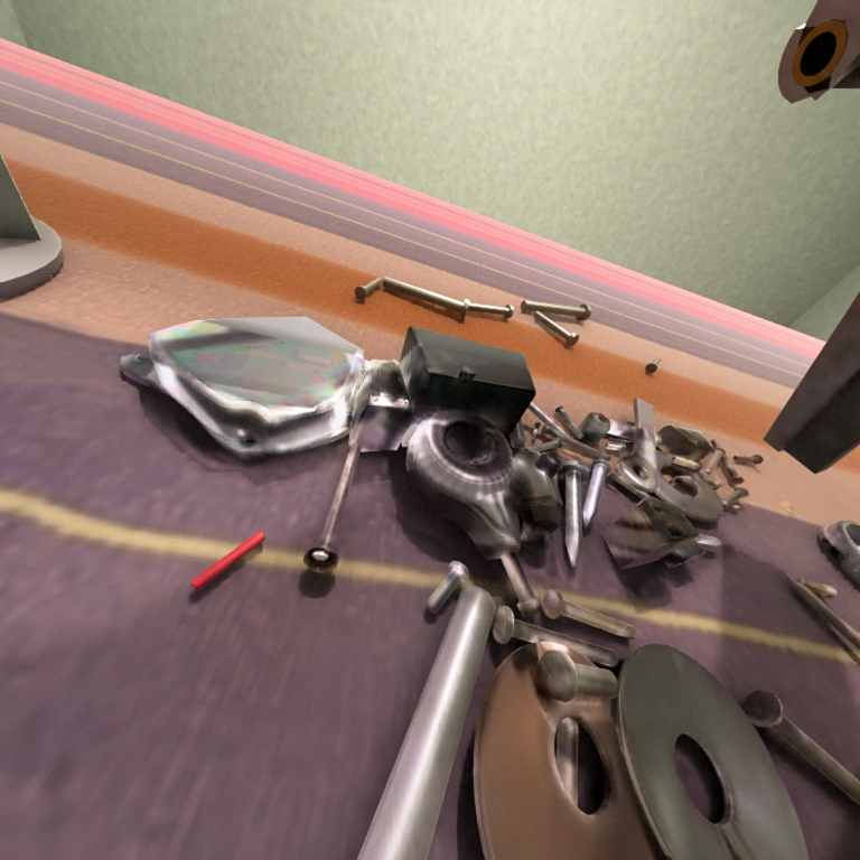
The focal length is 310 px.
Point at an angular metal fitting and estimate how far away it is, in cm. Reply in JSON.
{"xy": [672, 531], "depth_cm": 6.6}
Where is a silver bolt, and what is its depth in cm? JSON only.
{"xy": [426, 762], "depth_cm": 3.4}
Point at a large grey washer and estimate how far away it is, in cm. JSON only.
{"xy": [768, 818], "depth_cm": 4.3}
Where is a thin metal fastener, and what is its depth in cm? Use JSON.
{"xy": [815, 604], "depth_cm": 7.5}
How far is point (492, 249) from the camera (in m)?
0.27
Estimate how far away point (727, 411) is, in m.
0.15
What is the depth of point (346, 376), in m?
0.07
